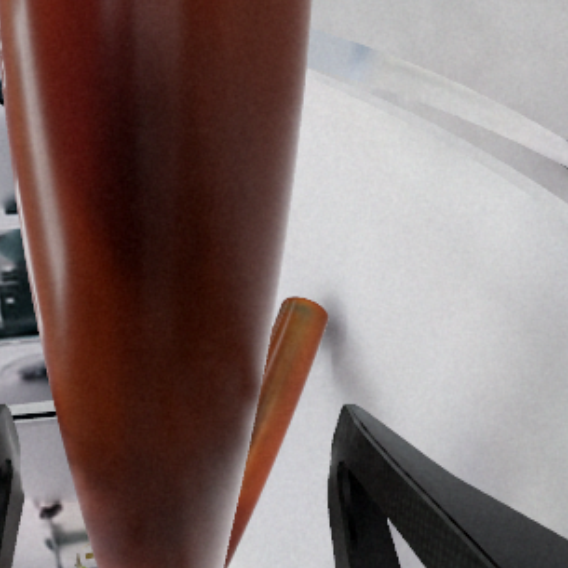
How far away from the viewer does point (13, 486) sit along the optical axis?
0.264 ft

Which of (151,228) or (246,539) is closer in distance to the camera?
(151,228)

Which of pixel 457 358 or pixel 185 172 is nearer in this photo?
pixel 185 172

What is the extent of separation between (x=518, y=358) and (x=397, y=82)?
47.6cm

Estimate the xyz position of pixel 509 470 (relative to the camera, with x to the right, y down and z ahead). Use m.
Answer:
(0.058, 0.043, 0.106)

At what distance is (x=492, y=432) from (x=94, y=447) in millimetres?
96

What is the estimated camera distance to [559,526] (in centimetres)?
9.0

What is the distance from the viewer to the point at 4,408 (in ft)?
0.274

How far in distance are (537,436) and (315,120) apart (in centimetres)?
12.6

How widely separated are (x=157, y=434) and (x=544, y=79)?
3.203 feet

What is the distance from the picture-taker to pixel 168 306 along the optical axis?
47mm

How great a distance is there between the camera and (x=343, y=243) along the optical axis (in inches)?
6.50

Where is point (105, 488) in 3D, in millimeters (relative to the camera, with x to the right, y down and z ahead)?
(-26, 31, 64)

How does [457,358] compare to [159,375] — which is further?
[457,358]

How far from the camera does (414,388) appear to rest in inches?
5.41

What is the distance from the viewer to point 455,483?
2.69 inches

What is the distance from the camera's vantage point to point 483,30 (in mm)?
874

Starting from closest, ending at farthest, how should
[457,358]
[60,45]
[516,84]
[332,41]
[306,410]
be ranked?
[60,45] → [457,358] → [306,410] → [332,41] → [516,84]

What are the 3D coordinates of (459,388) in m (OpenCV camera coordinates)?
(0.048, 0.026, 0.122)

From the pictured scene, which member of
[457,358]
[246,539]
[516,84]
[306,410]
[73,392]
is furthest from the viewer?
[516,84]

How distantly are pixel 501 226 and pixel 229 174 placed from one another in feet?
0.285

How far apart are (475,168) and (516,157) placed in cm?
88.9

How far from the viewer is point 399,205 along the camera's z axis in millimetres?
139
